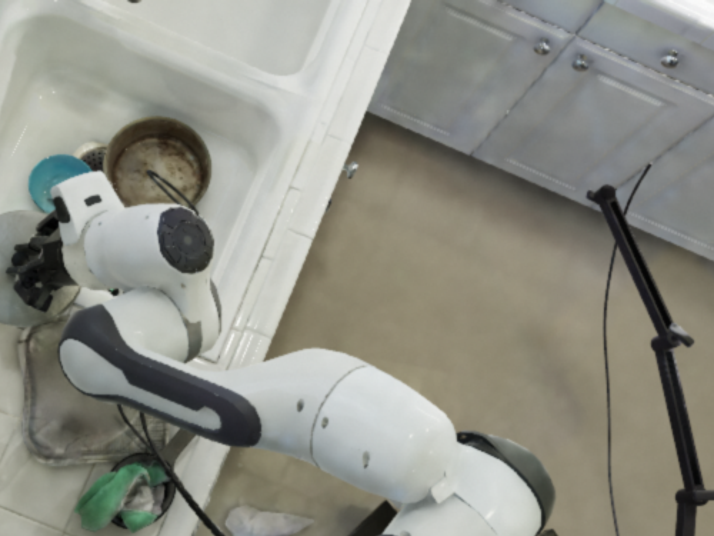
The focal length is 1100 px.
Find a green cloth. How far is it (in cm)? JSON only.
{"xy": [137, 496], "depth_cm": 141.5}
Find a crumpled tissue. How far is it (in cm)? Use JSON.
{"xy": [260, 529], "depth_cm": 234.9}
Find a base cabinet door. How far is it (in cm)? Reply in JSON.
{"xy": [637, 119], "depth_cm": 213.0}
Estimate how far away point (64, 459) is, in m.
1.438
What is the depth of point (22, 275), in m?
1.339
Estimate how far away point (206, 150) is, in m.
1.698
